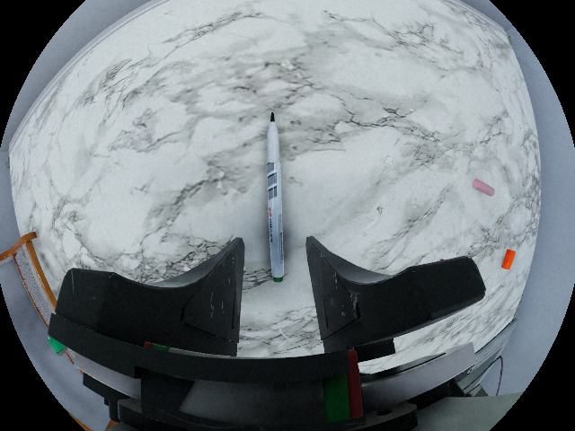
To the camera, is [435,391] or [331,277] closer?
[435,391]

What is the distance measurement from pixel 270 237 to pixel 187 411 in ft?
0.472

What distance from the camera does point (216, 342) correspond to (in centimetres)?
7.2

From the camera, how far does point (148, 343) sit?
0.020 meters

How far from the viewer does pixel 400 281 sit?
0.033 metres

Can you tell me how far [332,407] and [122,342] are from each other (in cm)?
2.9

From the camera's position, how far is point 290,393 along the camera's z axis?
0.017 metres

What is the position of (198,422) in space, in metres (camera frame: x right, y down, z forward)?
(-0.011, 0.025, 0.014)

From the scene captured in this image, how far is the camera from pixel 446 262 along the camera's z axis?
0.030 m

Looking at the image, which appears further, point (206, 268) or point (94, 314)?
point (206, 268)

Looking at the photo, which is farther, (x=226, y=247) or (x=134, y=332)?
(x=226, y=247)

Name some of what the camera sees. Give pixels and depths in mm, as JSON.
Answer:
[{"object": "white pen", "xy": [273, 238], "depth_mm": 157}]

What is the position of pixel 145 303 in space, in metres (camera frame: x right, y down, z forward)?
(-0.031, 0.020, 0.035)

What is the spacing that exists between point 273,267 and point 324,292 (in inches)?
2.99

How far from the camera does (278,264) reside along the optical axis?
6.34 inches

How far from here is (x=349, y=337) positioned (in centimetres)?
6.0

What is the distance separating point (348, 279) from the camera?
0.064m

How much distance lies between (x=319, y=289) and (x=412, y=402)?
85 mm
